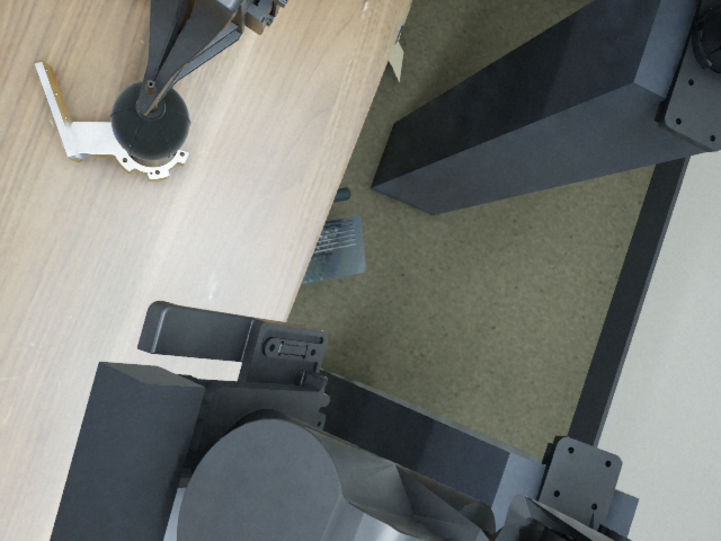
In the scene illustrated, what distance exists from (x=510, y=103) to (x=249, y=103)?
481mm

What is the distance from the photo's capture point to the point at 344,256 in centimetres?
120.0

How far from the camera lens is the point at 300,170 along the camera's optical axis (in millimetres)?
669

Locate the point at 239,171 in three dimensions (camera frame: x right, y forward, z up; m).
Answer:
(-0.097, 0.655, 0.079)

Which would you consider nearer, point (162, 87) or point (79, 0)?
point (162, 87)

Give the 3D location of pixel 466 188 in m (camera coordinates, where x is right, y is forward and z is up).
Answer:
(0.175, 1.337, 0.134)

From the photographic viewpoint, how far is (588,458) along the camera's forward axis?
0.727 metres

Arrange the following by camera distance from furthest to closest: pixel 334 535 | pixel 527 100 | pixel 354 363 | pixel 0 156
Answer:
1. pixel 354 363
2. pixel 527 100
3. pixel 0 156
4. pixel 334 535

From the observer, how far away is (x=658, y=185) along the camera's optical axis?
173.1 cm

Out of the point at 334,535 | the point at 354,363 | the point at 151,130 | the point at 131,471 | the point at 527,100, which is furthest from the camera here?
the point at 354,363

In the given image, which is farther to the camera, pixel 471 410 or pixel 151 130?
pixel 471 410

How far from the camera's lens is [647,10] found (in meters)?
0.787

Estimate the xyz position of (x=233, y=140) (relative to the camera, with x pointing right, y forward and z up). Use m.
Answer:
(-0.102, 0.654, 0.105)

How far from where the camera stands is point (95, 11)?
627 mm

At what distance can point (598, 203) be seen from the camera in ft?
5.683

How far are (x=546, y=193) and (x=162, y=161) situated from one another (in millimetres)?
1194

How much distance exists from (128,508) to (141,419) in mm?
29

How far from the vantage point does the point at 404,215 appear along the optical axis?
1.613 m

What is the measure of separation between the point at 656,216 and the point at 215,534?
5.297 ft

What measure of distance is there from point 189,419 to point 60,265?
39.3cm

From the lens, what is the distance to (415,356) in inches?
63.52

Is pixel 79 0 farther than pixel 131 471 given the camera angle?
Yes

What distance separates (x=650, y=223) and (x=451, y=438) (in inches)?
41.08
